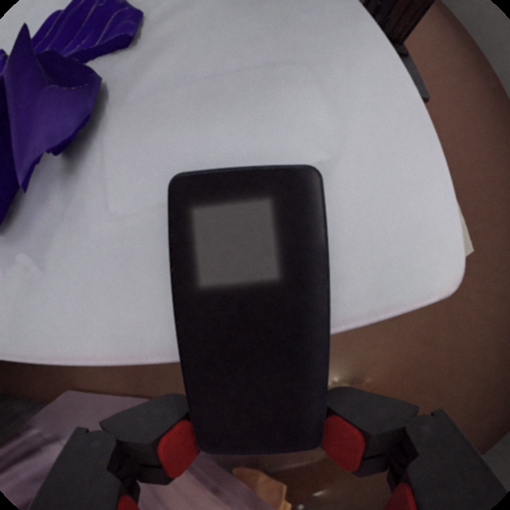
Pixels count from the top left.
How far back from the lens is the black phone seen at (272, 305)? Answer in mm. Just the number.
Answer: 103
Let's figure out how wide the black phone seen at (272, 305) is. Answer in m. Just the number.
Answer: 0.071
